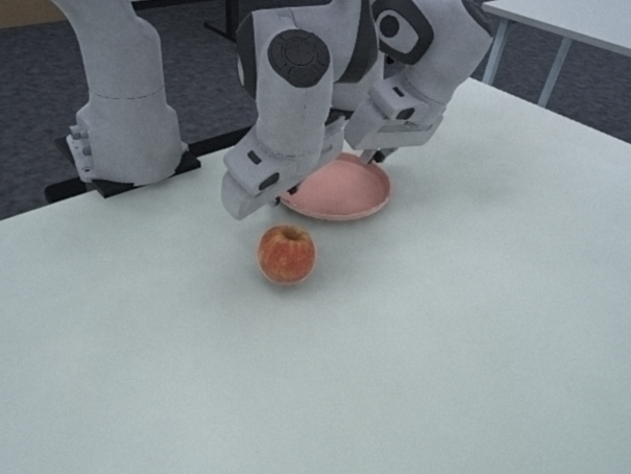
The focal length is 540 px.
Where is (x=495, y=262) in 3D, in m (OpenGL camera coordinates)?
(0.260, -0.036, -0.782)

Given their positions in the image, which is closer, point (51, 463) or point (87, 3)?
point (51, 463)

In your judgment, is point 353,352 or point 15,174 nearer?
point 353,352

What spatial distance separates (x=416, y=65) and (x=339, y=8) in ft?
0.611

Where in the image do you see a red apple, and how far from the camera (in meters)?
(296,251), 0.667 meters

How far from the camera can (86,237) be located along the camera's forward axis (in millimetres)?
754

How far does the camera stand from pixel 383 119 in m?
0.804

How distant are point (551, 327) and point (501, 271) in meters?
0.107

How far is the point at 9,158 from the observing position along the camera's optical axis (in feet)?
7.585

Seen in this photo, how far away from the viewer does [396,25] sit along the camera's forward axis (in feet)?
2.516

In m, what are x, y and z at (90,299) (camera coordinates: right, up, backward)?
(-0.275, -0.076, -0.664)

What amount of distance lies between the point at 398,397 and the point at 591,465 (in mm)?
196

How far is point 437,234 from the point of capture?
82.4 cm

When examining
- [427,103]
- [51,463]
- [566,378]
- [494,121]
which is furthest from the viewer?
[494,121]

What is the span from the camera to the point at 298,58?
0.573m

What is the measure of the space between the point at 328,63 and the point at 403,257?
1.023 ft

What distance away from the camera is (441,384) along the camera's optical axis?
605 mm

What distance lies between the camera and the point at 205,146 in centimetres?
134.8
